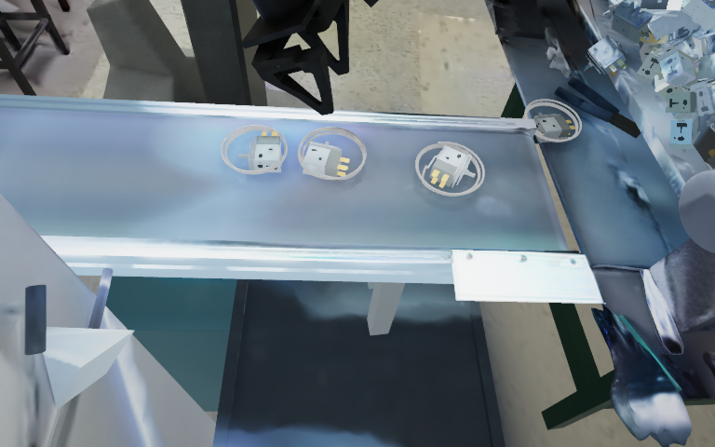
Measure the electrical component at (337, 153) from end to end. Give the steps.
True size ≈ 8.4 cm
Opposite edges: (297, 153), (365, 153)
Size in pixels = 365 - 297 = 68 px
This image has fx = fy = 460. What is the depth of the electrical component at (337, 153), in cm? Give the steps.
Distance from the camera = focal length · true size / size in pixels = 460 · 8.4 / 68 = 56.8 cm
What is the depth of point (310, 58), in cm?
39.9
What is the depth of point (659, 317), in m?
0.512
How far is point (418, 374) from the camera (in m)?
0.692
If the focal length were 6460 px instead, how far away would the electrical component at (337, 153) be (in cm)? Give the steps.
Distance from the camera = focal length · true size / size in pixels = 6460 · 8.4 / 68 = 798.0 cm
